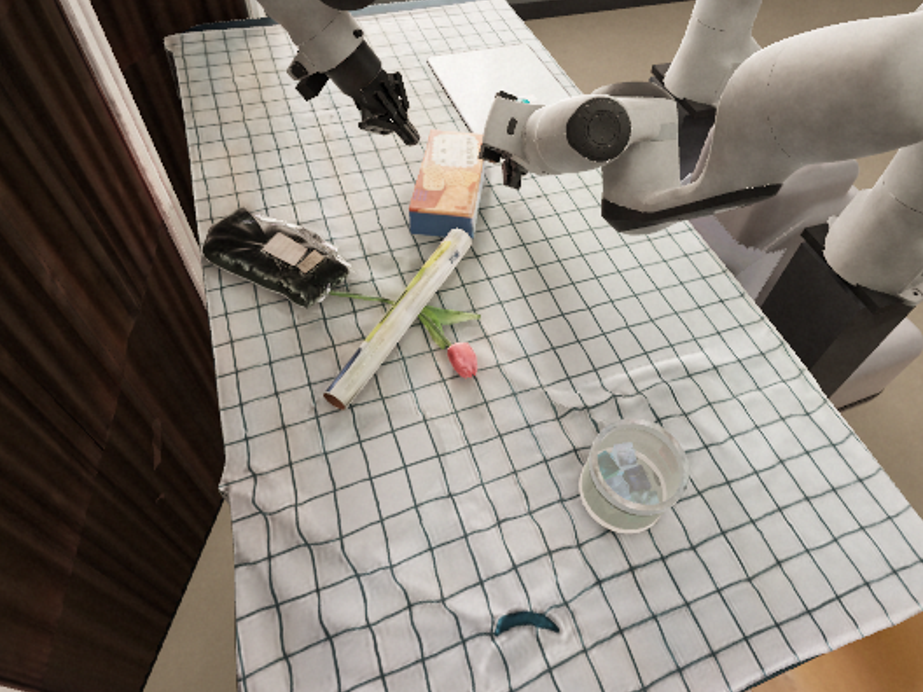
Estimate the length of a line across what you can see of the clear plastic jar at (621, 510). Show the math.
Actual size ≈ 8.4 cm
Edges: (579, 480), (646, 528)
Size in the image = √((646 − 579)² + (528 − 480)²) = 82 px
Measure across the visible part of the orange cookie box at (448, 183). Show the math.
Actual size ≈ 9.8 cm
Edges: (418, 178), (482, 189)
Size in the image = √((482 − 418)² + (189 − 178)²) = 65 px
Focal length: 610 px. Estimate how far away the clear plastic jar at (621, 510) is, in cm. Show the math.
Depth = focal length × actual size ÷ size in the image = 610 × 8.4 ÷ 82 = 62.5 cm
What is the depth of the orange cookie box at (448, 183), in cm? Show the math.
Depth = focal length × actual size ÷ size in the image = 610 × 9.8 ÷ 65 = 92.0 cm
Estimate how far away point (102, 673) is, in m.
0.969
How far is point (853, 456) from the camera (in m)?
0.733
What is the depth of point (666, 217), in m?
0.691
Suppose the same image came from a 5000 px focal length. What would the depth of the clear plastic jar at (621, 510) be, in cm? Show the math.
Depth = focal length × actual size ÷ size in the image = 5000 × 8.4 ÷ 82 = 512.2 cm
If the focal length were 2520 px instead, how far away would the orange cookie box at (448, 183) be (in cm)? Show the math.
Depth = focal length × actual size ÷ size in the image = 2520 × 9.8 ÷ 65 = 379.9 cm
